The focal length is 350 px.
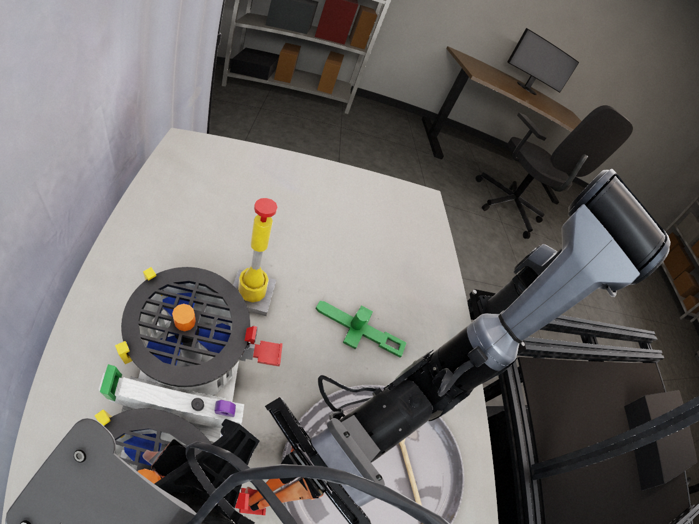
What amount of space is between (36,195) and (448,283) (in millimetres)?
738

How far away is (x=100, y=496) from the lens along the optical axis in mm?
93

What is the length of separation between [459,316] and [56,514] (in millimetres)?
636

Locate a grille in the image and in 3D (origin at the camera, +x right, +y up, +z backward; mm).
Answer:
[130,325], at (-238, -69, -326)

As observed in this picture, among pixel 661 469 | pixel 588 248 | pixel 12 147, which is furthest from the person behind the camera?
pixel 661 469

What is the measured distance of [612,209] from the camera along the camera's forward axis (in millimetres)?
237

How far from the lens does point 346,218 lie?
69.6 centimetres

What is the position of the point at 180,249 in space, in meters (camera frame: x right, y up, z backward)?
(-0.279, 0.021, -0.532)

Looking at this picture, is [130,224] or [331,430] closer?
[331,430]

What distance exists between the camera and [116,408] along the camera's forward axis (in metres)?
0.35

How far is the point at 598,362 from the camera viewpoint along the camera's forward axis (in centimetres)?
70.0

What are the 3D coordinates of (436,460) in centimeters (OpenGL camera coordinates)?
(12.6, -28.8, -44.0)

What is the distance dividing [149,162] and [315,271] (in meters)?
0.42

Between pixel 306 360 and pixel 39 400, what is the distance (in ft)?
1.29

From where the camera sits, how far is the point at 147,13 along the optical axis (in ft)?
1.67

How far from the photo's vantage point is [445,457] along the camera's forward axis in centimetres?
44.4

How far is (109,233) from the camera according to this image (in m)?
0.50

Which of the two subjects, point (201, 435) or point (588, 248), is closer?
point (588, 248)
